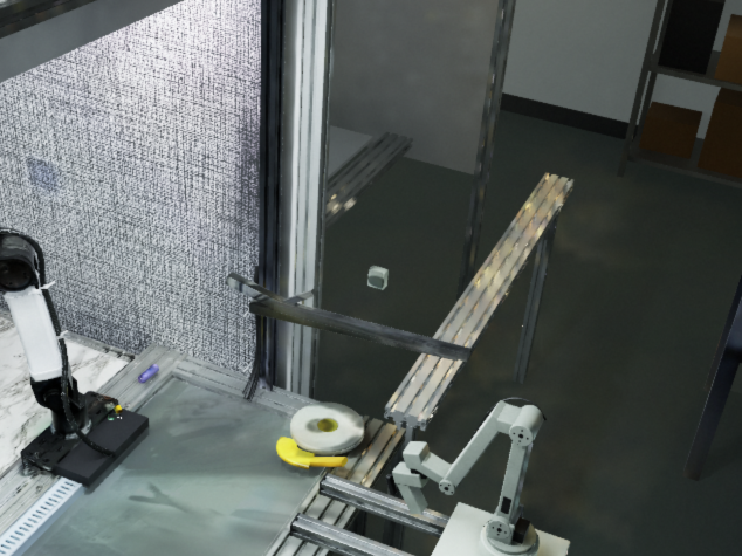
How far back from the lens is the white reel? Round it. 1.9 meters
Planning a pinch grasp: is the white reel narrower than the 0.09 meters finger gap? No
